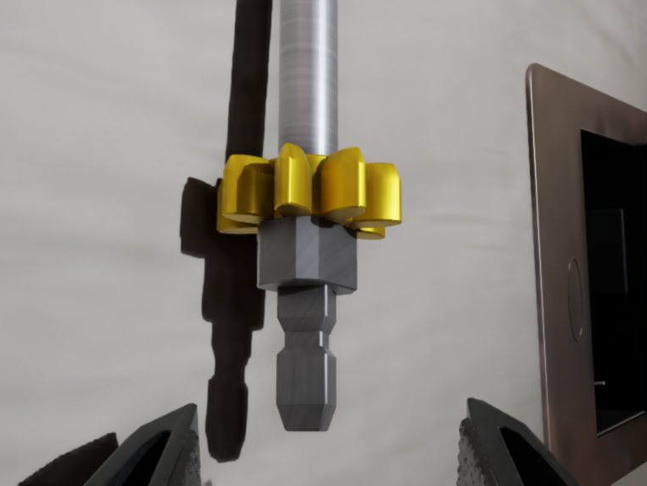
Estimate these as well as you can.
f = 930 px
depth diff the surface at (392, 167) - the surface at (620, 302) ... -21 cm.
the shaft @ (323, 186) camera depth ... 15 cm.
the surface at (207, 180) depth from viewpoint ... 16 cm.
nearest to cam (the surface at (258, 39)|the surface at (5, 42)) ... The surface at (5, 42).
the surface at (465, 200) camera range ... 24 cm.
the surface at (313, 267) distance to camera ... 14 cm.
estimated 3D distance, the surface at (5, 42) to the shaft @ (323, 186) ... 5 cm.
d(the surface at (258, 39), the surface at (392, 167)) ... 4 cm.
